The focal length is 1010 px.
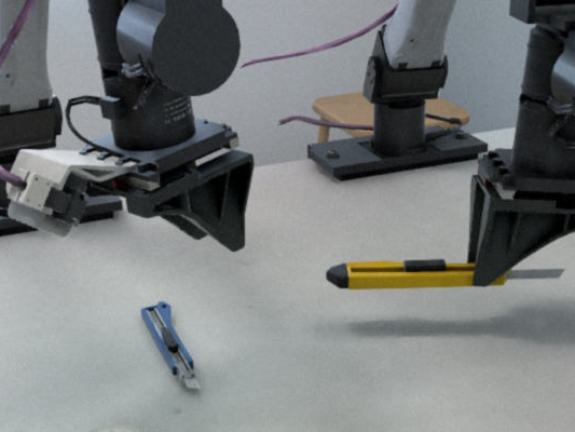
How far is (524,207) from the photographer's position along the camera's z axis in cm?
77.3

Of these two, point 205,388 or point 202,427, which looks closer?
point 202,427

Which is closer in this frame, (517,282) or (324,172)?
(517,282)

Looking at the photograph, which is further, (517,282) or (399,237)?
(399,237)

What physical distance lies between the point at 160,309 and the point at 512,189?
1.054 ft

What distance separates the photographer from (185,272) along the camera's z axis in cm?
97.0

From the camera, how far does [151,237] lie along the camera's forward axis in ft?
3.451

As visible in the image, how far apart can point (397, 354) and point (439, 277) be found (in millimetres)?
72

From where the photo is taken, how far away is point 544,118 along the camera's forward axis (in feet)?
2.500

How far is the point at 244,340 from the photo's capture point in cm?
84.4

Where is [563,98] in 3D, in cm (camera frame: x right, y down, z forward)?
(19.5, -8.3, 71.6)

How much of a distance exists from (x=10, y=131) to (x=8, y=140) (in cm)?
1.3

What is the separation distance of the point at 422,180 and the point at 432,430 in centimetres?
51.2

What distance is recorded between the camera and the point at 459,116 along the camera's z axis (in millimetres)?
2460

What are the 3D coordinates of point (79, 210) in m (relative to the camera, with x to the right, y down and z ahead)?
(-0.132, -0.004, 0.636)

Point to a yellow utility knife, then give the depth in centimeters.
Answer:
(368,275), 82.1 centimeters

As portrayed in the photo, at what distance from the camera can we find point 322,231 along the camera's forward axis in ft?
3.462

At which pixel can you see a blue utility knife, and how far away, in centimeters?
(166, 348), 82.0 centimeters

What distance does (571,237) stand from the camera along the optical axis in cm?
102.8
